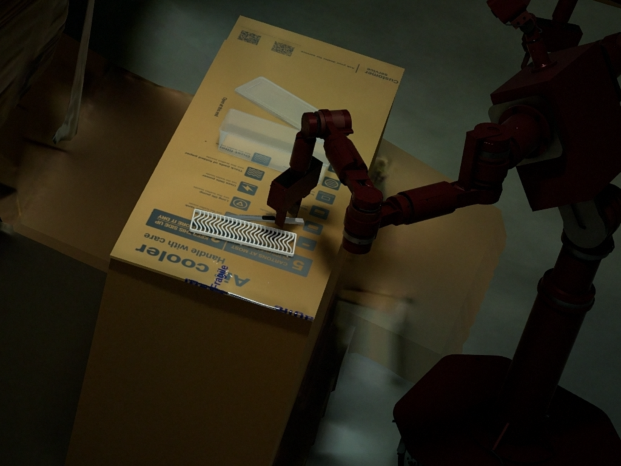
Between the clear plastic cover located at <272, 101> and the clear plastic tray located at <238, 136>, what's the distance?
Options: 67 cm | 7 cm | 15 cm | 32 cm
32 cm
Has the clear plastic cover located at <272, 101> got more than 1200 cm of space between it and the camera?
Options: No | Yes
No
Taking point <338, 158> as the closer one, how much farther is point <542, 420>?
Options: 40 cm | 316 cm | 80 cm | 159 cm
80 cm
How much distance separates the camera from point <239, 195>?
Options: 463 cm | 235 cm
463 cm
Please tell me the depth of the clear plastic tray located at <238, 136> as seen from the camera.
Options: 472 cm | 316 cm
472 cm
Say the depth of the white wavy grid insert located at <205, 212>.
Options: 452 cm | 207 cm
452 cm
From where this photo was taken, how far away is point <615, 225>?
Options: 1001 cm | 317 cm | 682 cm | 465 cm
465 cm
